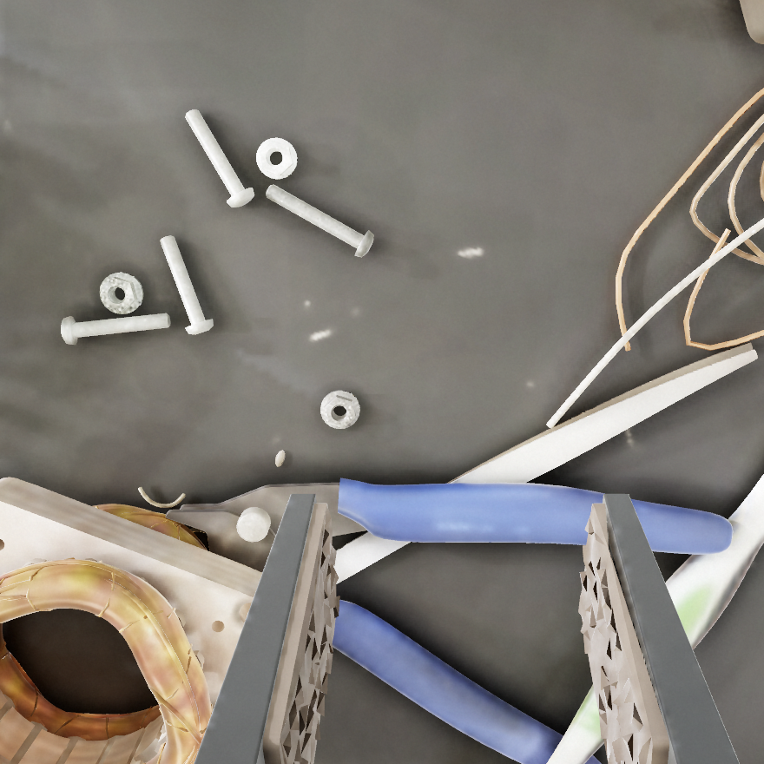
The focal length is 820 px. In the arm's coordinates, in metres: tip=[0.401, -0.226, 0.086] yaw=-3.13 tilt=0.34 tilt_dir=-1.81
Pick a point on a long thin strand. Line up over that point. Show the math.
Long thin strand: pixel (644, 319)
Going straight down, the gripper lands at: (431, 450)
Offset right in the picture ≈ 0.051 m
Offset up in the picture ≈ 0.033 m
Picture right, in the arm's axes = (cos(yaw), sin(yaw)) = (cos(-3.13), sin(-3.13)) = (-1.000, -0.012)
Picture up, in the arm's axes = (-sin(yaw), cos(yaw)) = (0.012, -1.000)
Move = offset right × picture right + offset up × picture up = 0.051 × (-1.000, -0.012) + 0.033 × (0.012, -1.000) = (-0.051, -0.034) m
Target = tip + move = (0.401, -0.226) + (-0.051, -0.034) = (0.350, -0.260) m
Length of the move = √((-0.051)² + (-0.034)²) = 0.061 m
Lined up already (within 0.02 m)? 0.061 ≥ 0.02, so no
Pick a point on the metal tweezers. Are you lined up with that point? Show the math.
Metal tweezers: pixel (545, 457)
Going straight down, the gripper lands at: (431, 450)
Offset right in the picture ≈ 0.028 m
Offset up in the picture ≈ -0.001 m
Picture right, in the arm's axes = (cos(yaw), sin(yaw)) = (cos(-3.13), sin(-3.13)) = (-1.000, -0.012)
Picture up, in the arm's axes = (-sin(yaw), cos(yaw)) = (0.012, -1.000)
Move = offset right × picture right + offset up × picture up = 0.028 × (-1.000, -0.012) + (-0.001) × (0.012, -1.000) = (-0.028, 0.001) m
Target = tip + move = (0.401, -0.226) + (-0.028, 0.001) = (0.373, -0.225) m
Length of the move = √((-0.028)² + 0.001²) = 0.028 m
Lined up (within 0.02 m)? 0.028 ≥ 0.02, so no
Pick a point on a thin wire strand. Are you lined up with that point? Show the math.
Thin wire strand: pixel (658, 209)
Going straight down, the gripper lands at: (431, 450)
Offset right in the picture ≈ 0.055 m
Offset up in the picture ≈ 0.059 m
Picture right, in the arm's axes = (cos(yaw), sin(yaw)) = (cos(-3.13), sin(-3.13)) = (-1.000, -0.012)
Picture up, in the arm's axes = (-sin(yaw), cos(yaw)) = (0.012, -1.000)
Move = offset right × picture right + offset up × picture up = 0.055 × (-1.000, -0.012) + 0.059 × (0.012, -1.000) = (-0.054, -0.060) m
Target = tip + move = (0.401, -0.226) + (-0.054, -0.060) = (0.347, -0.286) m
Length of the move = √((-0.054)² + (-0.060)²) = 0.081 m
Lined up (within 0.02 m)? 0.081 ≥ 0.02, so no
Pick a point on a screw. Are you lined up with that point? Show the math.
Screw: pixel (71, 328)
Going straight down, the gripper lands at: (431, 450)
Offset right in the picture ≈ -0.083 m
Offset up in the picture ≈ 0.033 m
Picture right, in the arm's axes = (cos(yaw), sin(yaw)) = (cos(-3.13), sin(-3.13)) = (-1.000, -0.012)
Picture up, in the arm's axes = (-sin(yaw), cos(yaw)) = (0.012, -1.000)
Move = offset right × picture right + offset up × picture up = -0.083 × (-1.000, -0.012) + 0.033 × (0.012, -1.000) = (0.083, -0.032) m
Target = tip + move = (0.401, -0.226) + (0.083, -0.032) = (0.484, -0.258) m
Length of the move = √(0.083² + (-0.032)²) = 0.089 m
Lined up (within 0.02 m)? 0.089 ≥ 0.02, so no
